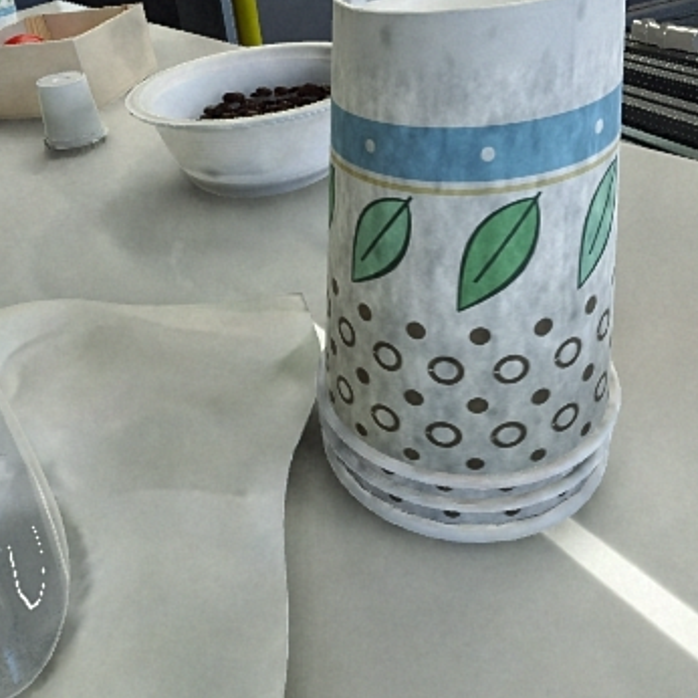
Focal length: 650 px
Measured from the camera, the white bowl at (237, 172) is 13.9 in away.
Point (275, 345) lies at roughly 9.8 in from the camera.
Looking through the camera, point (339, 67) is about 5.5 in away.
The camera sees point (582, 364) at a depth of 6.6 in.
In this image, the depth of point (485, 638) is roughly 6.8 in.
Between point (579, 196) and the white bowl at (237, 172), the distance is 9.8 in.
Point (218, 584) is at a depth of 6.8 in.
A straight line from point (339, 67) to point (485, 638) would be 5.6 in long.
